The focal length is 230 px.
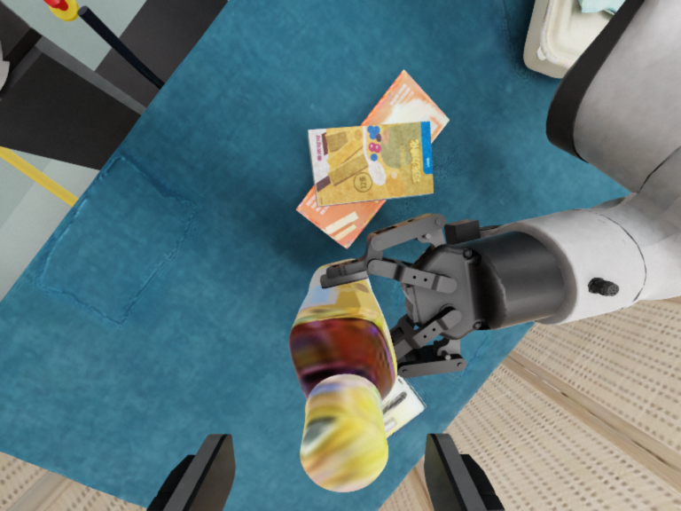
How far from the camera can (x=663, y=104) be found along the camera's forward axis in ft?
0.44

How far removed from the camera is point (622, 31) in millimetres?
148

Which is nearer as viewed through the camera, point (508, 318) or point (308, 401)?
point (308, 401)

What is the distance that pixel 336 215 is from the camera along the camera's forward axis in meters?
0.31

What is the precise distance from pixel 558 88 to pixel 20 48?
567mm

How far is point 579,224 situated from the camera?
0.551ft

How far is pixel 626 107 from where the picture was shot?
0.15 metres

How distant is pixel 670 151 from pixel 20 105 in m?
0.64

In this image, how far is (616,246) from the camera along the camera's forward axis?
156mm

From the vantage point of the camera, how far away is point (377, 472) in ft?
0.28

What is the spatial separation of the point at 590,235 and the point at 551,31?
0.35 m

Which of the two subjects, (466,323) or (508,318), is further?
(466,323)

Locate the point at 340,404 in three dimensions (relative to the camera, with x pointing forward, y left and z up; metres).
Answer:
(0.088, 0.000, -0.057)

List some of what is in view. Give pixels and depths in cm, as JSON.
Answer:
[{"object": "snack box", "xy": [374, 149], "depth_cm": 28.1}]

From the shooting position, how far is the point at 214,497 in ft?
0.23

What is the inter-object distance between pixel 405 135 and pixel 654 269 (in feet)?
0.79

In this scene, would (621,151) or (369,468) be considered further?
(621,151)

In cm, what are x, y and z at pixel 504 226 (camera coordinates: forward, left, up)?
(21.5, -15.3, 2.7)
